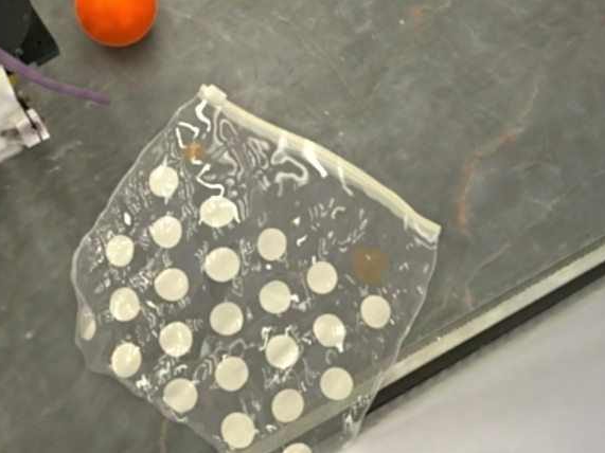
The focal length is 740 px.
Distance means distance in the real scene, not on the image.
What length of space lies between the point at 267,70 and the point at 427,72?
0.157m

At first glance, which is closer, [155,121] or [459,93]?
[155,121]

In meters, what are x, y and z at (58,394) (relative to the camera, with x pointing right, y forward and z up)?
(-0.210, 0.633, -0.145)

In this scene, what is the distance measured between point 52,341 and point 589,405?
429 mm

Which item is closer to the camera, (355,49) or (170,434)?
(170,434)

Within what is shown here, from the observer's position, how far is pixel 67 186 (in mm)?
669

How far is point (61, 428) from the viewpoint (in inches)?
24.75

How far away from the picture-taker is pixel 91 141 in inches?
26.81

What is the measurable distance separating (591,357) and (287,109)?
341 mm

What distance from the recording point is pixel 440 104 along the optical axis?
0.734m

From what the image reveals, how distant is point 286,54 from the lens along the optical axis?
0.724 m

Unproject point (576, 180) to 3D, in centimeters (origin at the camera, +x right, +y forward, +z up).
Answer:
(25.5, 73.5, 4.5)

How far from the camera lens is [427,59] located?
74.2 centimetres

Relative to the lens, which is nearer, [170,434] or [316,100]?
[170,434]

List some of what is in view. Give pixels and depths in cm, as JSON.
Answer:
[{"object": "clear zip top bag", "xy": [244, 326], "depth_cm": 63.5}]

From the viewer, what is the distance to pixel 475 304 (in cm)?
69.8

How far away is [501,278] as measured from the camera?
0.706 metres

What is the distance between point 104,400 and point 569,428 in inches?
15.27
